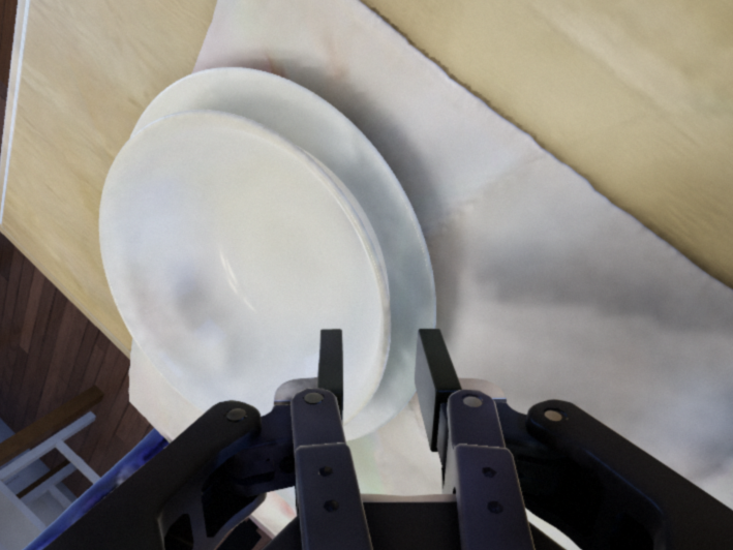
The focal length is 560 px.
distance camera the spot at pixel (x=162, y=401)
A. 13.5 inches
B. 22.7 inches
A
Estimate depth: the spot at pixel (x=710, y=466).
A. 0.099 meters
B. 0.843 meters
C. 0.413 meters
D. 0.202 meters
D
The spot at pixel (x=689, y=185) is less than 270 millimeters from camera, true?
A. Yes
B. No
A
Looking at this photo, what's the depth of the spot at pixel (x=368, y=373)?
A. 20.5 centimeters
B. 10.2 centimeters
A
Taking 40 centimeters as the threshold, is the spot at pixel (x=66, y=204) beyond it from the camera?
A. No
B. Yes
A
